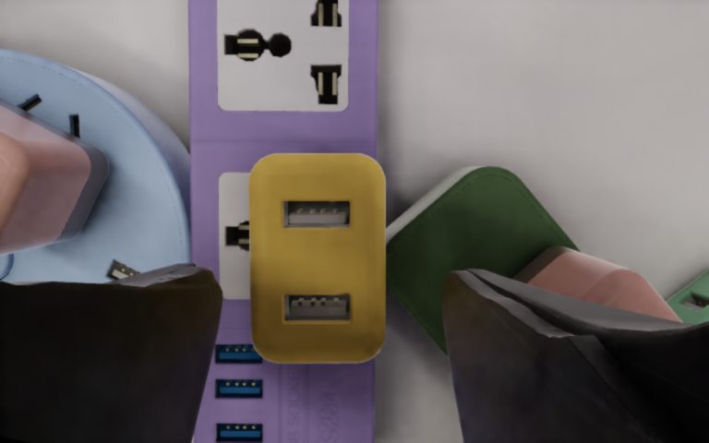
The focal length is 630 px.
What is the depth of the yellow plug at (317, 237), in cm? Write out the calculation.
Actual size ≈ 4.1 cm
Edge pixels: (317, 153), (317, 363)
Apparent size = 363 − 153 = 210 px
Distance = focal length × actual size / apparent size = 630 × 4.1 / 210 = 12.3 cm
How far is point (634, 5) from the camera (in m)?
0.194
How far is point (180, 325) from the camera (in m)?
0.106
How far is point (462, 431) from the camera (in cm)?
11.4
